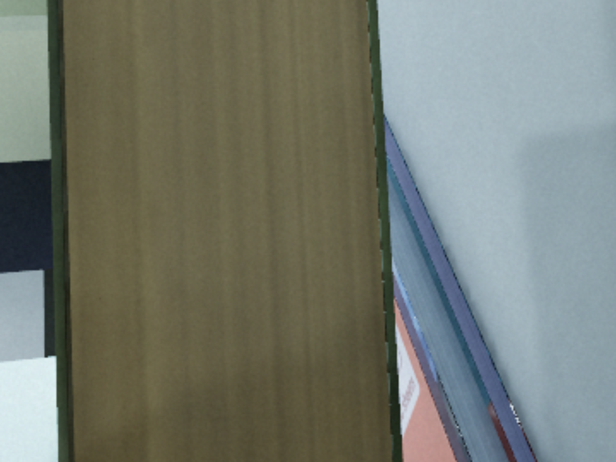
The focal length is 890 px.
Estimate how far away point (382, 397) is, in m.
0.065
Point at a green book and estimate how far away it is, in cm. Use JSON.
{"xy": [283, 317], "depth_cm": 6.4}
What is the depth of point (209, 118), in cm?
6.5
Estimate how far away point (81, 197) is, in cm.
6.2
